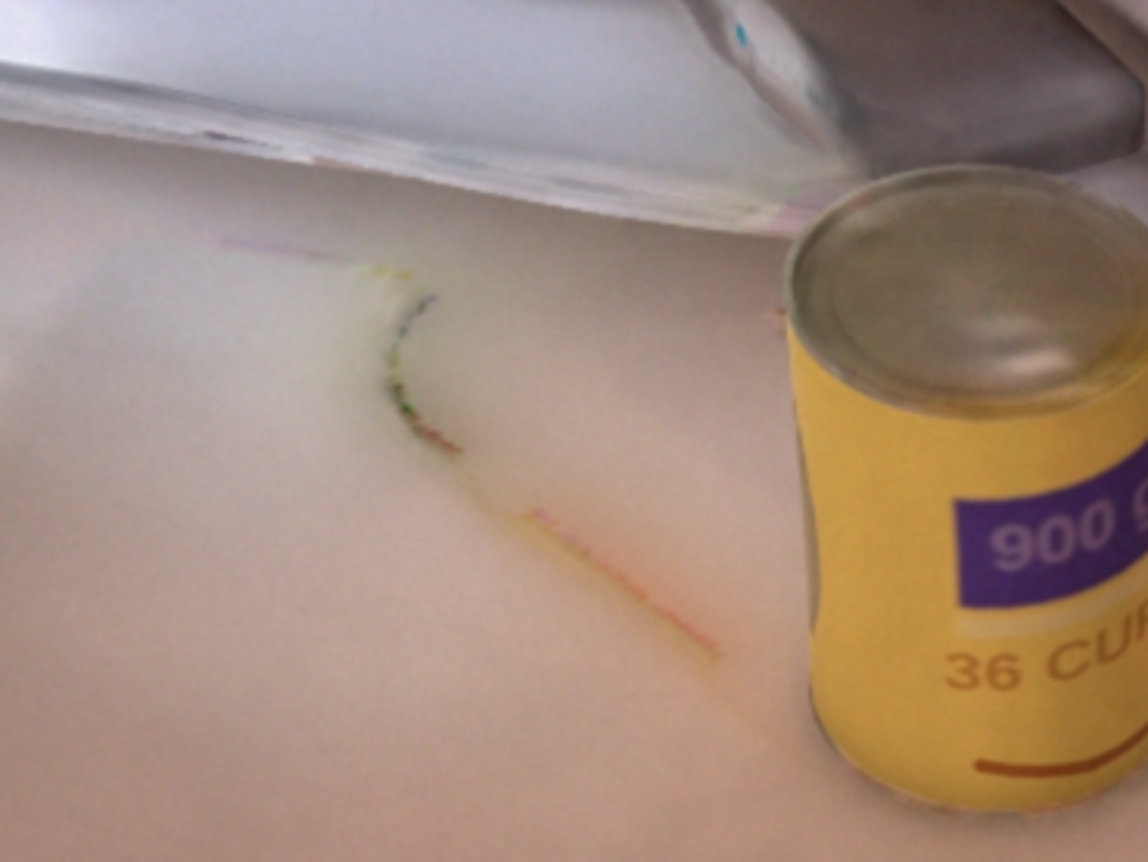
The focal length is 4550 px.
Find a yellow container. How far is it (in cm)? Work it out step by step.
Position in the image: (959, 493)
Endpoints: (974, 165), (1003, 817)
Size in the image = sqrt((1003 - 974)^2 + (817 - 165)^2) = 653 px
Real size ≈ 16.4 cm
Distance from the camera = focal length * real size / size in the image = 4550 * 16.4 / 653 = 114.3 cm
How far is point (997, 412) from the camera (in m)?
1.076
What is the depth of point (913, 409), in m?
1.079
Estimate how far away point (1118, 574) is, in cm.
111.4
